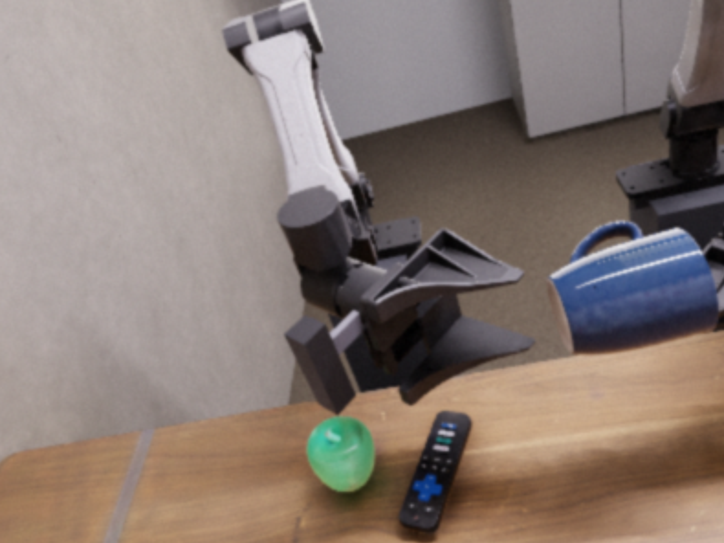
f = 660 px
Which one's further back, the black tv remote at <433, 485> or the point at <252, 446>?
point at <252, 446>
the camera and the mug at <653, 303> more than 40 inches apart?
no
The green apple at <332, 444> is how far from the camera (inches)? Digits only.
26.4
